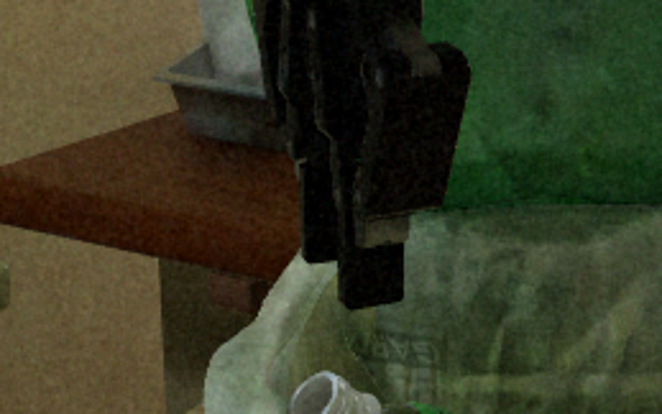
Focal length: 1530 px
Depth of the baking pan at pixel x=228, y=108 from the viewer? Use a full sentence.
From where the picture was taken, the baking pan at pixel x=228, y=108 is about 1.133 meters away.
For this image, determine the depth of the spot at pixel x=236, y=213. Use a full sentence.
In this image, the depth of the spot at pixel x=236, y=213 is roughly 1.002 meters.
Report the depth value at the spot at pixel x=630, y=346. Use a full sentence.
The camera's distance to the spot at pixel x=630, y=346 comes out to 0.697 meters.
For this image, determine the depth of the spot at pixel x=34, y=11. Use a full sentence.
The depth of the spot at pixel x=34, y=11 is 2.244 meters.
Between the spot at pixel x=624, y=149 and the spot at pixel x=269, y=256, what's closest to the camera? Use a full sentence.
Depth-wise, of the spot at pixel x=624, y=149 and the spot at pixel x=269, y=256, the nearer is the spot at pixel x=624, y=149.
